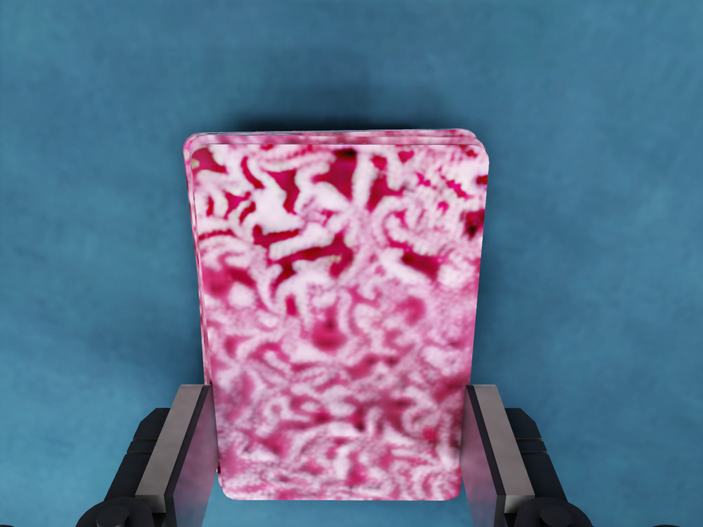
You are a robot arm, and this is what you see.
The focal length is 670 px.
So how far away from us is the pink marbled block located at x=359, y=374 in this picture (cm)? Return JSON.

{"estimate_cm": 14.8}

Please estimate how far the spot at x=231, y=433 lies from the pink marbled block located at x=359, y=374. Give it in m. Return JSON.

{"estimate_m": 0.033}

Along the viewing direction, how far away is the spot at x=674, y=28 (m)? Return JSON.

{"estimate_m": 0.144}

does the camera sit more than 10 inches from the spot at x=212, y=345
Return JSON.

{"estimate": false}

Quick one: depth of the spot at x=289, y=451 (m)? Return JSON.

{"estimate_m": 0.157}

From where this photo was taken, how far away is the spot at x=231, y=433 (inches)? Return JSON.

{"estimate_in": 6.1}

